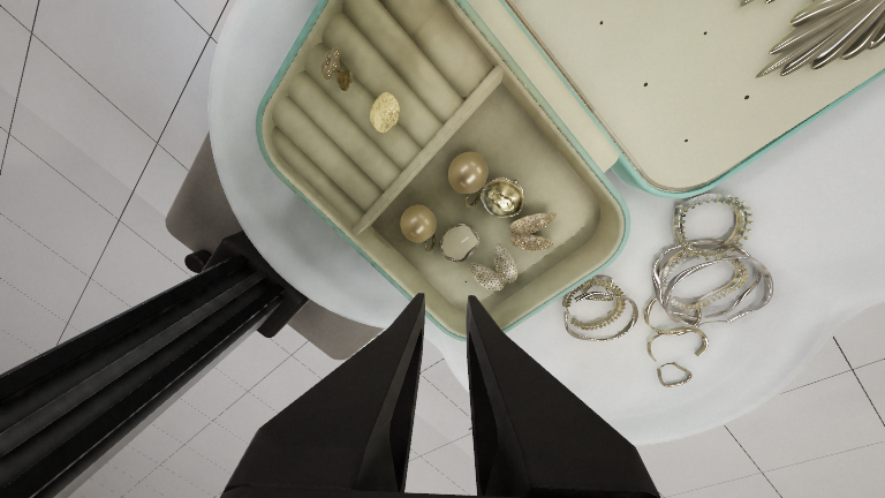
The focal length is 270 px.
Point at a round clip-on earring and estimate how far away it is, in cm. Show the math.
Location: (505, 190)
Opposite edges: (480, 197), (524, 197)
Size in pixels = 524 − 480 = 44 px
Real size ≈ 2.1 cm
Depth = focal length × real size / size in pixels = 270 × 2.1 / 44 = 12.9 cm
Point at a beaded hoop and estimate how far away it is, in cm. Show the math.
Location: (733, 202)
Opposite edges: (713, 193), (713, 255)
Size in pixels = 255 − 193 = 62 px
Real size ≈ 3.1 cm
Depth = focal length × real size / size in pixels = 270 × 3.1 / 62 = 13.5 cm
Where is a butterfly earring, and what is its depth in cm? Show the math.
Location: (505, 271)
Opposite edges: (478, 281), (512, 257)
Size in pixels = √((512 − 478)² + (281 − 257)²) = 42 px
Real size ≈ 2.4 cm
Depth = focal length × real size / size in pixels = 270 × 2.4 / 42 = 15.4 cm
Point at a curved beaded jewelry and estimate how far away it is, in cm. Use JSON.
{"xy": [617, 308], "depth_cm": 15.9}
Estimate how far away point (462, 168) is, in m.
0.122
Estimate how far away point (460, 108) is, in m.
0.112
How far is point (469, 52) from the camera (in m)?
0.107
